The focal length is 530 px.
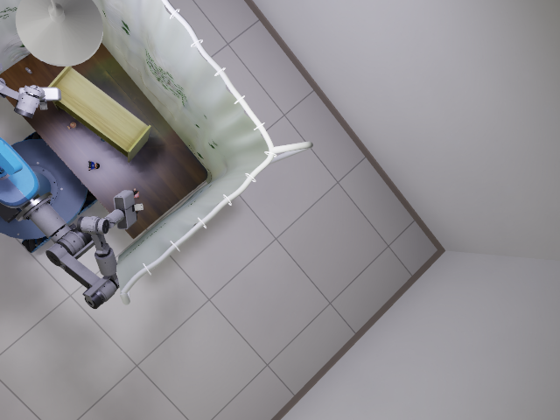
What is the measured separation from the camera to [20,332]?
312.1 cm

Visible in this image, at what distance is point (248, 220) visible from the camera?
3.525 m

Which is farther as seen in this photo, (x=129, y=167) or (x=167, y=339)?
(x=167, y=339)

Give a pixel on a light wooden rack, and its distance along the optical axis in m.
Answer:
(131, 136), 2.284 m

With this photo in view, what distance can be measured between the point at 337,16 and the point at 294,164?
108.4cm

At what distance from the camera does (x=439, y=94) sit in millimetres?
2656

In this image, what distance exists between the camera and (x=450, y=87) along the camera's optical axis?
2.551 metres

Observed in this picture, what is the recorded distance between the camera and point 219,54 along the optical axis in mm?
3496

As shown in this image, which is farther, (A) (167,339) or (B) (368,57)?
(A) (167,339)

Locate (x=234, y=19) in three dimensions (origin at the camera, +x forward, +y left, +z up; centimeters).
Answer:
(353.0, 30.8, 127.4)

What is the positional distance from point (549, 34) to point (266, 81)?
199.1cm

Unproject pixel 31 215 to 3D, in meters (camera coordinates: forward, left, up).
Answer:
(2.108, 0.995, -0.023)

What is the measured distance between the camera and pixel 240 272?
3.502 metres

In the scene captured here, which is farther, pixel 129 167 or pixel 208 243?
pixel 208 243

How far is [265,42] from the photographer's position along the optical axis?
3.588m

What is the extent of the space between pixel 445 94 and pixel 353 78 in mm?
724

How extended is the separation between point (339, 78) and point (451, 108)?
0.881m

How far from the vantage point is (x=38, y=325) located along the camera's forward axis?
3.150 metres
